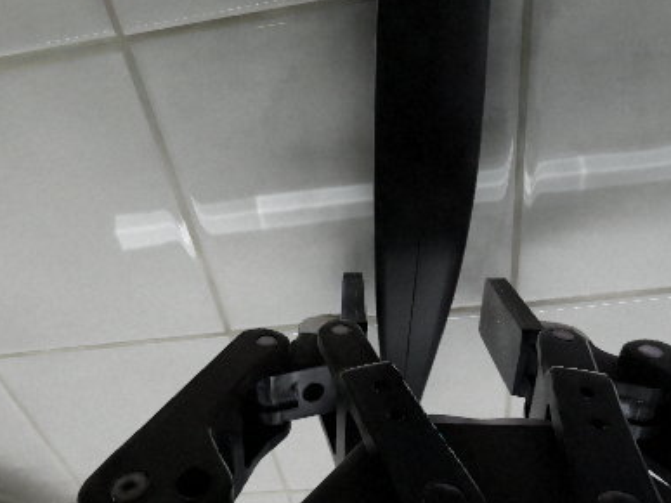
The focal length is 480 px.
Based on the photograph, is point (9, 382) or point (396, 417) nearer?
point (396, 417)

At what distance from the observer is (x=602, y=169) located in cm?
15.4

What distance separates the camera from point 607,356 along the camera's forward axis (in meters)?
0.124

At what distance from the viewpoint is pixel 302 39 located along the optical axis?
13.5 centimetres

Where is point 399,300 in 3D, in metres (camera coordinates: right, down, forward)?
(0.019, 0.015, 0.144)

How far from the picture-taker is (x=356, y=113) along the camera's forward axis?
0.479ft

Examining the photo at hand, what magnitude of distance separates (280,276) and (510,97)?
0.318ft

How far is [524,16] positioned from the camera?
0.132 metres

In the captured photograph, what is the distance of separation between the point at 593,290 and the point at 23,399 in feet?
0.814

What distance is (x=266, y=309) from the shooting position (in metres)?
0.188

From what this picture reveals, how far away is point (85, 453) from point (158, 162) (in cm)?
17.0

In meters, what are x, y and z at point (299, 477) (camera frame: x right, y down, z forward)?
(-0.019, 0.116, 0.246)

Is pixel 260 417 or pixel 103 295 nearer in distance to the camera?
pixel 260 417

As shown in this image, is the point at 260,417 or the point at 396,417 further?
the point at 260,417

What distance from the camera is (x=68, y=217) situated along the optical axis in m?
0.168

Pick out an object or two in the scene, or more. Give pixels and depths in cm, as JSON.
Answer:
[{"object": "black serving spoon", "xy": [439, 23], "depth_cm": 11.2}]

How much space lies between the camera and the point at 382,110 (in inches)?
4.74

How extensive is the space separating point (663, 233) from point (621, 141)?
40 millimetres
